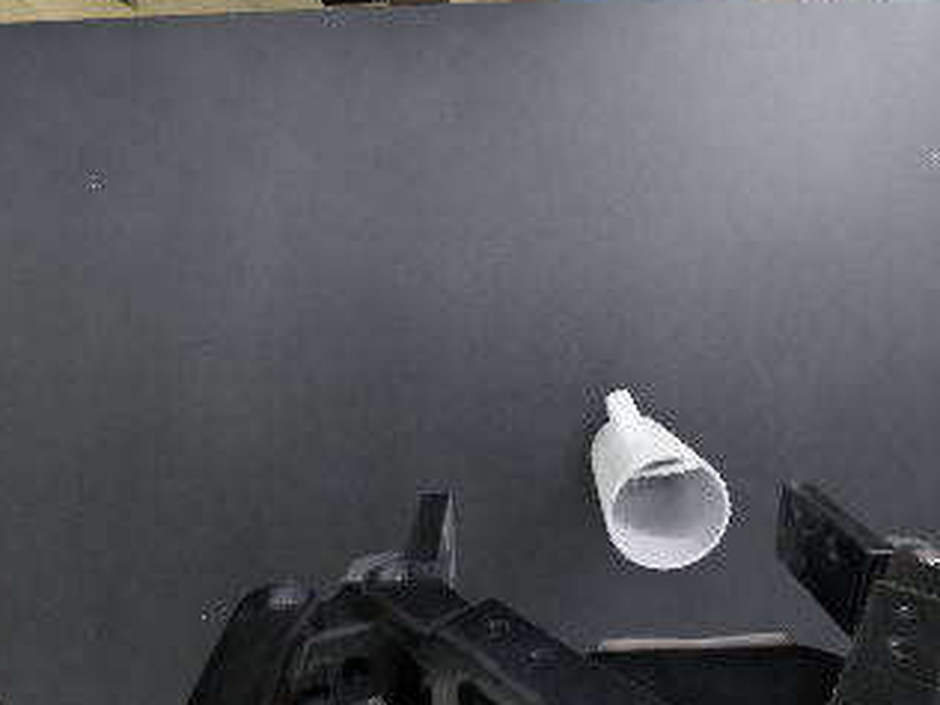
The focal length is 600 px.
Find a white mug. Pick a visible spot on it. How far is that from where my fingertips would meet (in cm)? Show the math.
Where the fingertips would meet: pixel (607, 498), depth ≈ 17.0 cm
White mug: pixel (682, 533), depth ≈ 45.0 cm
Ahead = object depth - fingertip depth = 45.0 - 17.0 = 28.0 cm
Right of the fingertips ≈ 10.1 cm
Down from the fingertips ≈ 6.9 cm
Straight-line distance = √(ahead² + right² + down²) = √(28.0² + 10.1² + 6.9²) = 30.6 cm
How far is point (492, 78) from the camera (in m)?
0.454
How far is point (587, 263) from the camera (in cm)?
49.1
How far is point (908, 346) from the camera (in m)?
0.514
